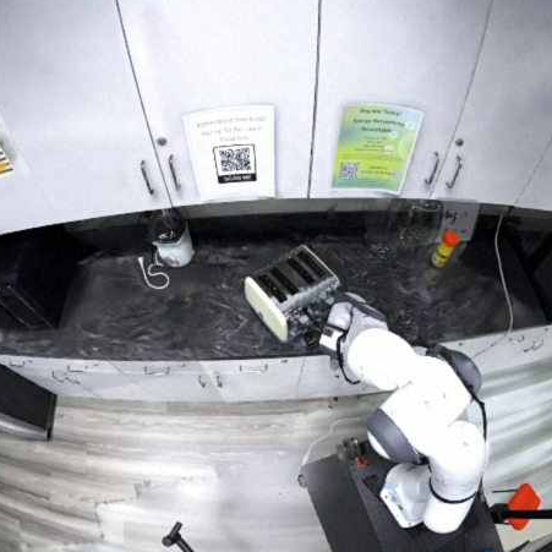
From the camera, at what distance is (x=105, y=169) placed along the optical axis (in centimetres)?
75.0

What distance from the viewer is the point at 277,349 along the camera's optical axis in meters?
1.129

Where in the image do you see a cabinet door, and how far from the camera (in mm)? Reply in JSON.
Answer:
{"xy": [403, 11], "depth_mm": 474}

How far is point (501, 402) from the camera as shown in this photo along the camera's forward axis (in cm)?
172.7

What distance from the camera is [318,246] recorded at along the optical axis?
140.9 centimetres

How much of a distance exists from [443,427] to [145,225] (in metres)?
1.367

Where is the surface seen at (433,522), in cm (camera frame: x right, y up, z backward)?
(34.7, -51.7, -48.4)

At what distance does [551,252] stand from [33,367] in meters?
2.953

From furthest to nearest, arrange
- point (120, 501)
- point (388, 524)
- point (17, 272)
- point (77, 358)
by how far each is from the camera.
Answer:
point (120, 501) → point (77, 358) → point (17, 272) → point (388, 524)

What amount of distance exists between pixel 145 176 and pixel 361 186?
0.596 m

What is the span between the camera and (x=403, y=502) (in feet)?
2.387

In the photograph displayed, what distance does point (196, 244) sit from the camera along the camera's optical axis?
141.9 centimetres

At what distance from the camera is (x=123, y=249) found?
4.625 ft

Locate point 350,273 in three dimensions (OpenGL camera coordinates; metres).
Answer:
(0.314, 0.011, -1.325)

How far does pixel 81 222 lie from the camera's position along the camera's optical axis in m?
1.303

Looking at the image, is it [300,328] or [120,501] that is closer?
[300,328]

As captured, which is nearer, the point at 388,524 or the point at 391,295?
the point at 388,524

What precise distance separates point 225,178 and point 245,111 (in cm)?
20.4
